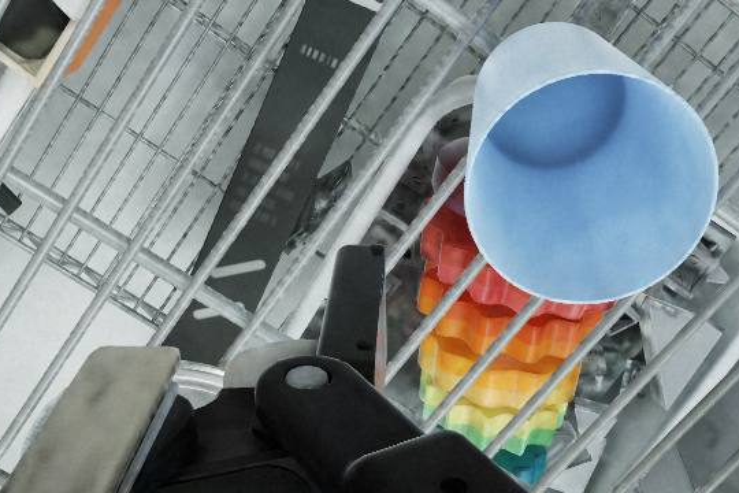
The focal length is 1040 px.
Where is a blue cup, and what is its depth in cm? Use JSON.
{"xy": [552, 204], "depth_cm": 24.7}
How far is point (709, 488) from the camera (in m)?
0.308
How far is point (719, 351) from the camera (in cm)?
80.3
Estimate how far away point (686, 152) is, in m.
0.213
